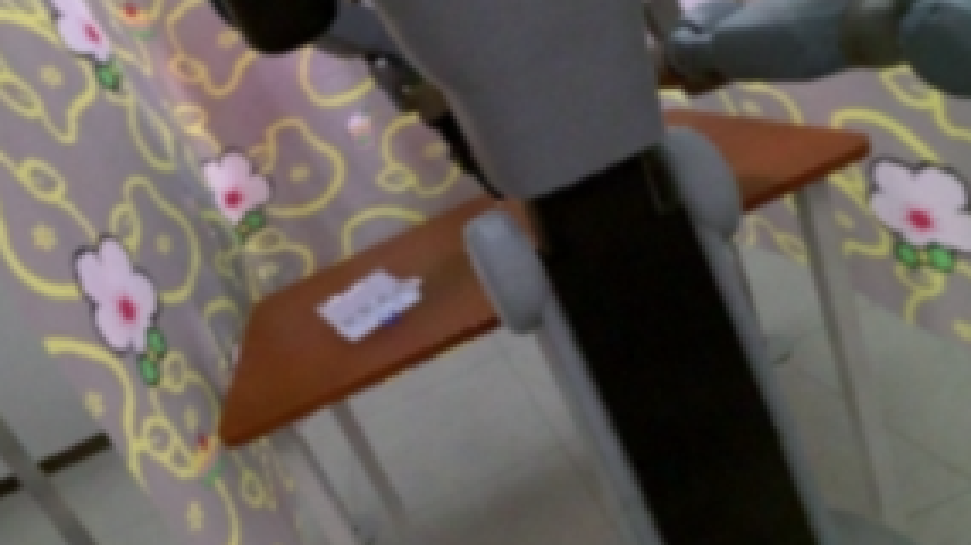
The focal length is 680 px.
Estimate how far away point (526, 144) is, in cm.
63.6
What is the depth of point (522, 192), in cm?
66.7
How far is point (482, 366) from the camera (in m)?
2.37
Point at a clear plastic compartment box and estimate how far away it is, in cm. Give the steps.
Location: (376, 301)
Edge pixels: (334, 326), (411, 279)
Span in pixels = sqrt((411 - 334)**2 + (326 - 279)**2) = 90 px
Actual span ~ 14.9 cm
Depth = focal length * actual span / span in pixels = 680 * 14.9 / 90 = 112.6 cm
